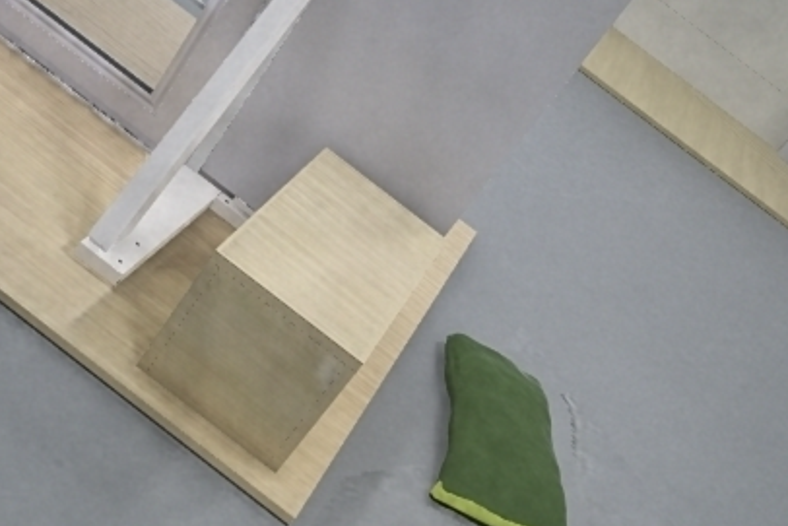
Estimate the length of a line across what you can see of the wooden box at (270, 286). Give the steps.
True size ~ 25.1 cm
Opposite edges: (218, 246), (366, 360)
Size in pixels = sqrt((366 - 218)**2 + (360 - 246)**2) = 187 px
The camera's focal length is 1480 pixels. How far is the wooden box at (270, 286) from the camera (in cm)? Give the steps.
Depth = focal length * true size / size in pixels = 1480 * 25.1 / 187 = 198.7 cm
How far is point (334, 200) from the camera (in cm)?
229.1
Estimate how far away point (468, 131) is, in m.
2.372
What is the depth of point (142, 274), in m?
2.274
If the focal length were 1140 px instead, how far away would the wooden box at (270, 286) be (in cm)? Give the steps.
Depth = focal length * true size / size in pixels = 1140 * 25.1 / 187 = 153.0 cm
